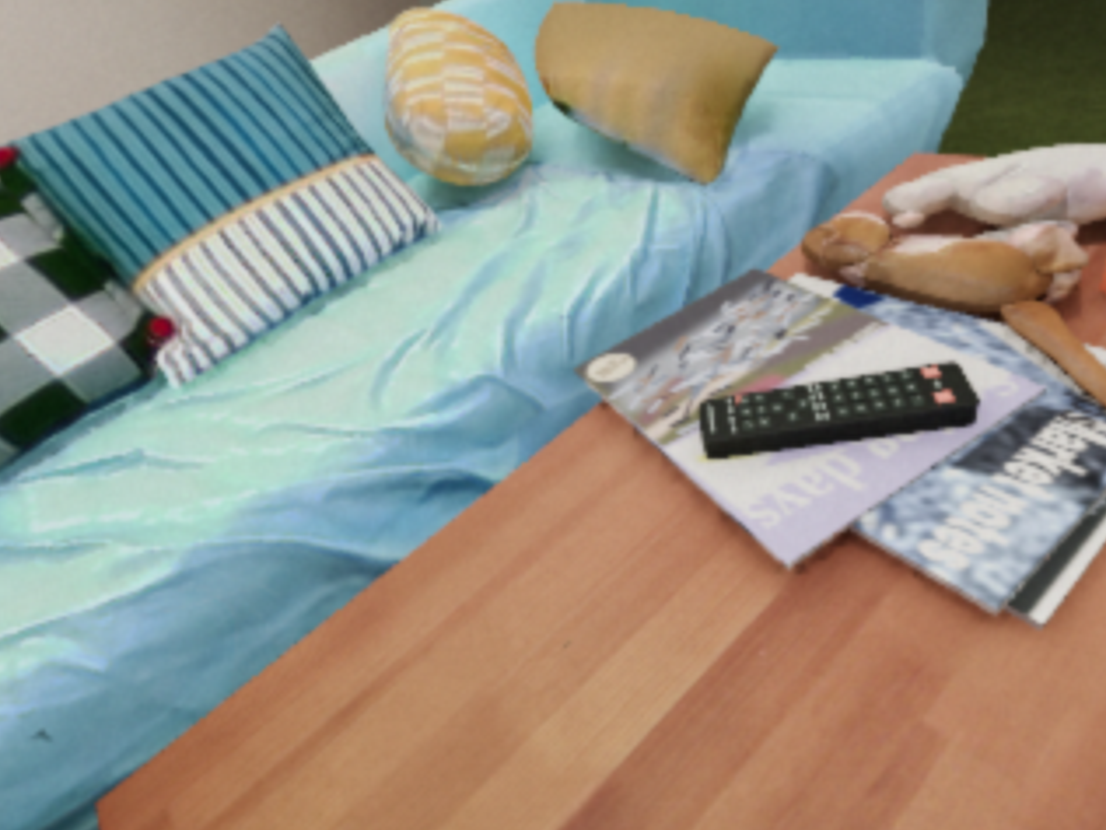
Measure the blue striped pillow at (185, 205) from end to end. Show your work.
True size ≈ 42.7 cm
Edge pixels: (84, 268), (342, 109)
Apparent size = √((342 - 84)² + (268 - 109)²) = 303 px
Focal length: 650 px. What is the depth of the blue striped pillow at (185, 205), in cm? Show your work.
Depth = focal length · true size / apparent size = 650 · 42.7 / 303 = 91.6 cm
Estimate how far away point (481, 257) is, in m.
0.892
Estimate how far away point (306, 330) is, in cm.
89.1
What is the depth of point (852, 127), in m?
0.893
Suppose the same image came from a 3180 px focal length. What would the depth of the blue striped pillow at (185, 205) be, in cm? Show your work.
Depth = focal length · true size / apparent size = 3180 · 42.7 / 303 = 448.1 cm
